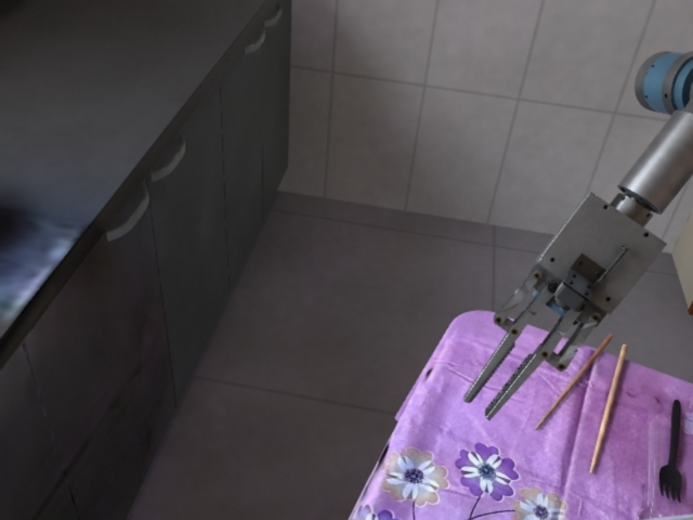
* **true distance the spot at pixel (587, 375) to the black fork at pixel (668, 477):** 17 centimeters
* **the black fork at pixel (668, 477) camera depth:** 85 centimeters
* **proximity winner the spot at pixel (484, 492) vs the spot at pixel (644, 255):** the spot at pixel (644, 255)
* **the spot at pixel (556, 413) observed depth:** 91 centimeters
